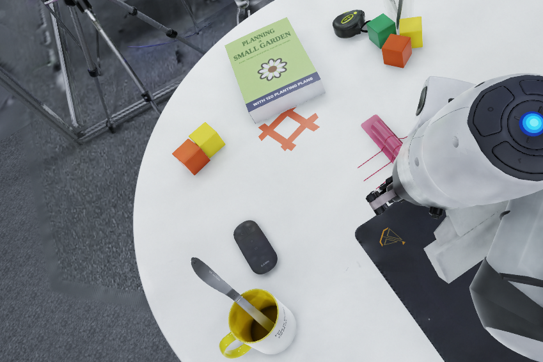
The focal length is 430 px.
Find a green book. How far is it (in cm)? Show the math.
Pixel: (267, 62)
Opposite edges: (238, 84), (307, 54)
Size in the image = sqrt((307 - 238)^2 + (84 - 54)^2) = 75 px
Actual size: about 17.6 cm
Depth = focal length * actual size / size in the image = 430 * 17.6 / 75 = 100.9 cm
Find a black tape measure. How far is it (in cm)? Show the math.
Pixel: (348, 29)
Opposite edges: (333, 29), (365, 19)
Size in the image = sqrt((365 - 333)^2 + (29 - 19)^2) = 34 px
Actual size: about 8.4 cm
Depth = focal length * actual size / size in the image = 430 * 8.4 / 34 = 106.2 cm
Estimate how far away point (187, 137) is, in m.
1.03
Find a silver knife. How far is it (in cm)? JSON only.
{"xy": [215, 279], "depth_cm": 66.1}
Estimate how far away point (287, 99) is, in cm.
97.4
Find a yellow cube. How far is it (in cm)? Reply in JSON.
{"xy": [414, 29], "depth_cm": 96.6}
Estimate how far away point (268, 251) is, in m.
0.81
